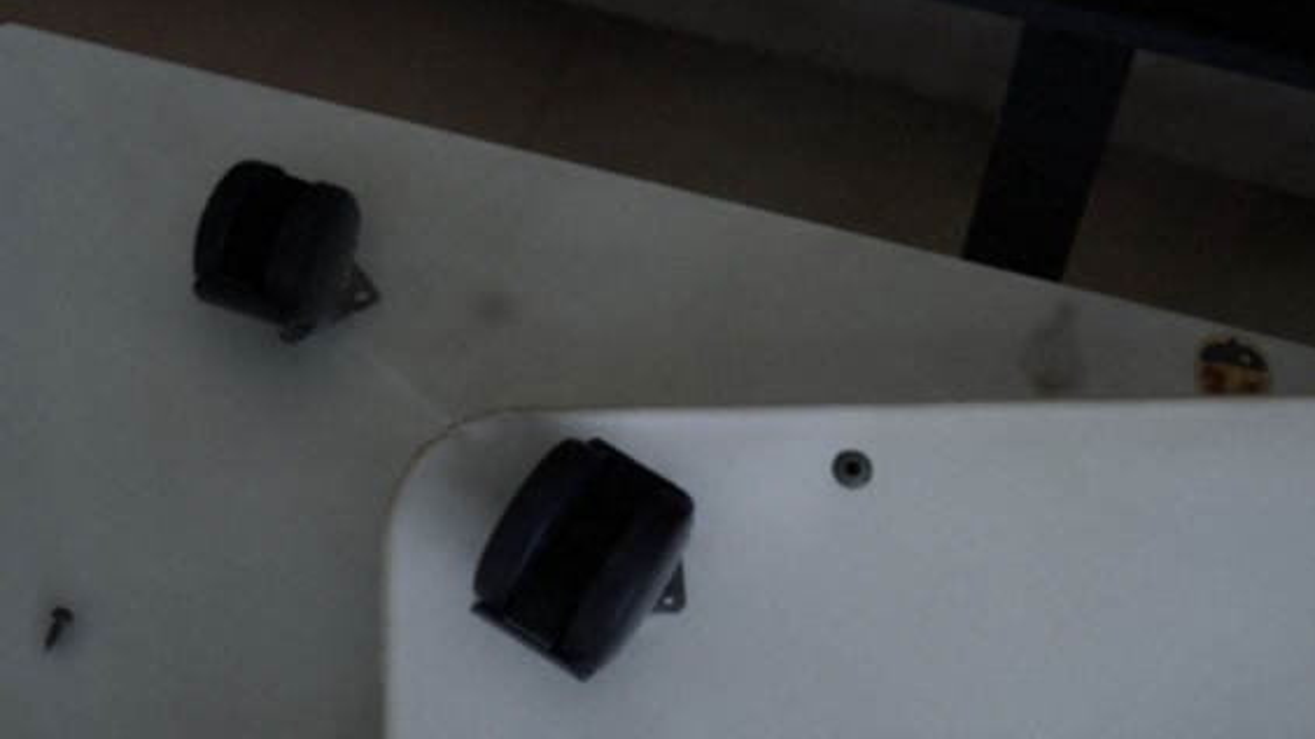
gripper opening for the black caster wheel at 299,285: 1.7 inches
